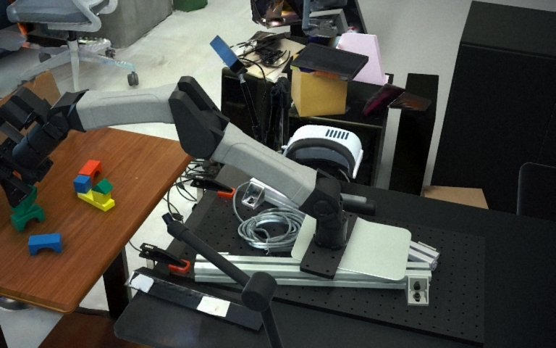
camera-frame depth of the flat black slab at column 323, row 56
2.32 m
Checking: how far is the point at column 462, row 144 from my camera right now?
2.48 m
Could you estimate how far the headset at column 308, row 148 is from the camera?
1.46 m
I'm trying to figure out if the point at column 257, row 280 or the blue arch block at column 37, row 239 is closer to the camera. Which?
the point at column 257, row 280
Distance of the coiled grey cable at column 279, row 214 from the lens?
1.35 m
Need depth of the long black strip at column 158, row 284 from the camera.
1.21 m
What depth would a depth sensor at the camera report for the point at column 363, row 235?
1.28 m
